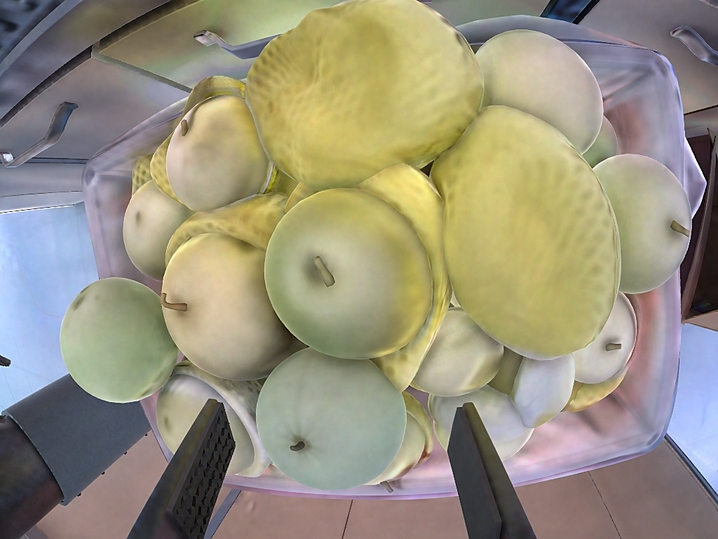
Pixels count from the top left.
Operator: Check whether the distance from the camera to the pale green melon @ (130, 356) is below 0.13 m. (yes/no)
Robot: no
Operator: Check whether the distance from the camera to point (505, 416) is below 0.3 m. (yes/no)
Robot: yes
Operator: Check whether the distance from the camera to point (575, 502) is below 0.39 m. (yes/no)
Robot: no
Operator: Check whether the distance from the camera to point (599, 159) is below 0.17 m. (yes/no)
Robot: no
